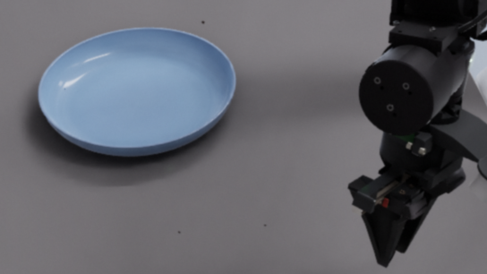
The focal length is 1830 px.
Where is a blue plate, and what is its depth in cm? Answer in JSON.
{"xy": [191, 75], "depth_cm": 188.0}
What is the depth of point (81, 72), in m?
1.88
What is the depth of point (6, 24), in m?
1.97
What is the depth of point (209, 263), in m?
1.67
